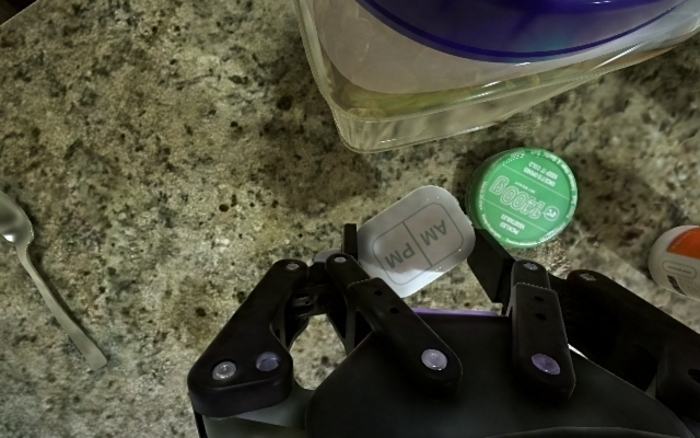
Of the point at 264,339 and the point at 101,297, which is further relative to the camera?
the point at 101,297

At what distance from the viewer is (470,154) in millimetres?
221

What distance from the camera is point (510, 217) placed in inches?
8.22

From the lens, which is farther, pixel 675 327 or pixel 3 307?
pixel 3 307

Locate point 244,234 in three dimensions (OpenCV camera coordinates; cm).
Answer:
(-8.2, 1.2, 23.4)

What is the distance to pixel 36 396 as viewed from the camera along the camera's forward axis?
258 millimetres

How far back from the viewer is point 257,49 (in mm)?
217

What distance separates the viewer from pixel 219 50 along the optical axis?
21.8 cm

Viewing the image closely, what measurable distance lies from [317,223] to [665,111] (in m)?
0.26

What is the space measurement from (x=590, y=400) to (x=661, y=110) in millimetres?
250

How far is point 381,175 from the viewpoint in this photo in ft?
0.74

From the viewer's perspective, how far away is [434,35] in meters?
0.07

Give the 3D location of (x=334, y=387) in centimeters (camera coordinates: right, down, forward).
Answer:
(-0.4, 3.9, 6.9)

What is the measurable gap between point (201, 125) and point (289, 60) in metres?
0.08

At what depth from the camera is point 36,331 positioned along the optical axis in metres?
0.25

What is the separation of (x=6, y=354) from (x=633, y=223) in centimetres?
51.5

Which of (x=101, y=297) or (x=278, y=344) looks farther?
(x=101, y=297)

